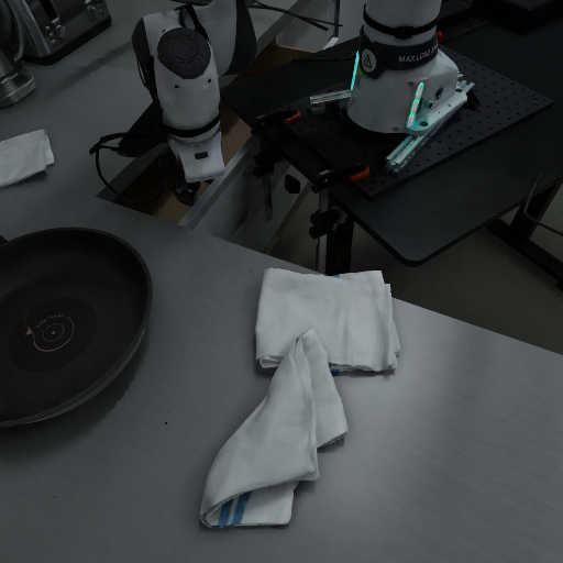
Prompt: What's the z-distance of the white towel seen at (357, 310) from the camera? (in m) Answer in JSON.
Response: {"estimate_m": 0.627}

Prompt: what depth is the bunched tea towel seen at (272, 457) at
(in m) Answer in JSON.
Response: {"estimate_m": 0.476}

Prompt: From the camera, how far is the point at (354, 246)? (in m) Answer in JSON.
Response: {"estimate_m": 1.942}

